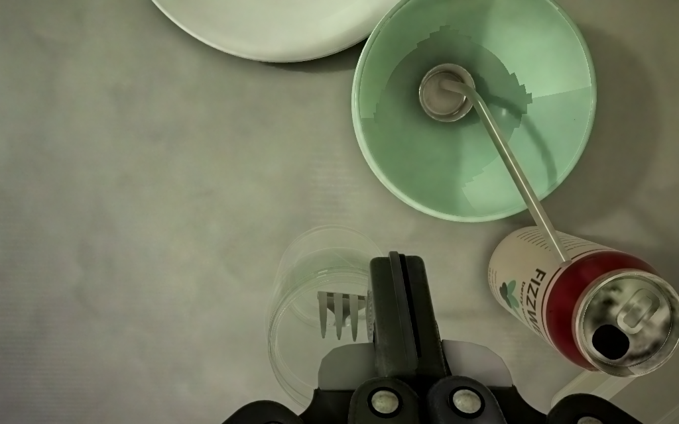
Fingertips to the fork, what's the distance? Close to 10 cm.
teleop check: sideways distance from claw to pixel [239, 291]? 8 cm left, approximately.
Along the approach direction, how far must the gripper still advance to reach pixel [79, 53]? Looks like 24 cm.
